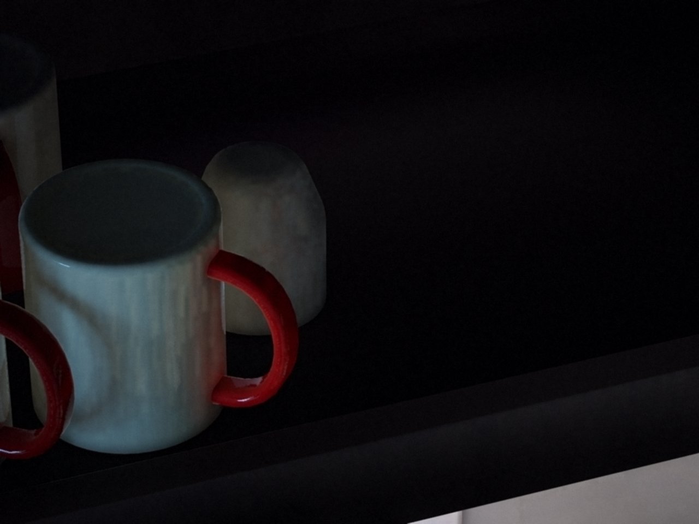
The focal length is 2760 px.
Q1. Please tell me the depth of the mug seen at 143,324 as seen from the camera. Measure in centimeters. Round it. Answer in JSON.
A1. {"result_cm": 109}

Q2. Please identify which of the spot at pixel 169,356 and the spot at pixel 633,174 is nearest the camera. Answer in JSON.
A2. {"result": "spot at pixel 169,356"}

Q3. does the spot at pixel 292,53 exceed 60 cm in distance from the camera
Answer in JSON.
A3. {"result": true}

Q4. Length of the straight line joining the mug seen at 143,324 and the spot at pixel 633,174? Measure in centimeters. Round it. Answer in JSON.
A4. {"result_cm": 31}

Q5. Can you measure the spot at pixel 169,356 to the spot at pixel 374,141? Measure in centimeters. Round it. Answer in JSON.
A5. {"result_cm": 25}

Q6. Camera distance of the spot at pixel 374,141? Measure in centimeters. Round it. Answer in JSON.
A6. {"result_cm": 133}

